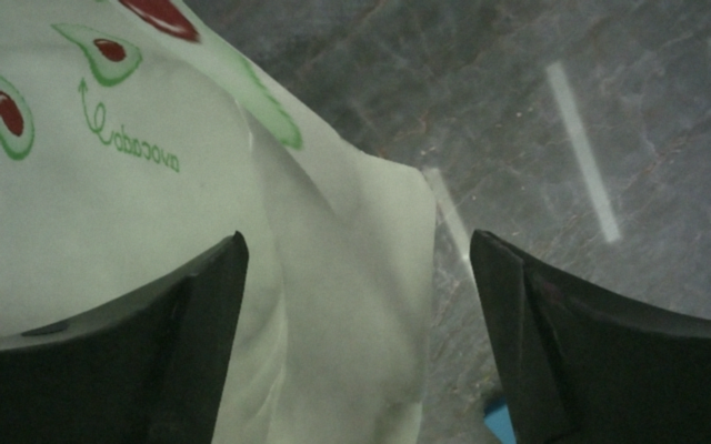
Q: What's the camera depth reading for point (630, 413)?
A. 13.2 cm
B. 1.7 cm
C. 3.4 cm
D. 6.7 cm
A: D
Q: Can you tell how far point (284, 350) is from the camera?
A. 20.6 cm
B. 39.0 cm
C. 5.7 cm
D. 10.8 cm
A: A
Q: Judging by depth only, is point (338, 244) nearer to the viewer than point (681, 248)?
A. Yes
B. No
A: A
Q: Looking at this photo, is point (379, 133) farther from the camera than point (493, 402)?
A. Yes
B. No
A: B
Q: what is distance between point (681, 248) and point (630, 413)
A. 38.1 cm
B. 26.0 cm
A: B
Q: what is distance of point (474, 195) to the camera
A. 12.5 cm
B. 25.1 cm
C. 50.2 cm
A: B
Q: Tell me how far it is between point (379, 133) and point (493, 402).
A. 20.4 cm
B. 11.7 cm
A: A
Q: Point (338, 244) is how far from point (474, 195)?
A. 10.6 cm
B. 27.5 cm
C. 17.1 cm
A: C
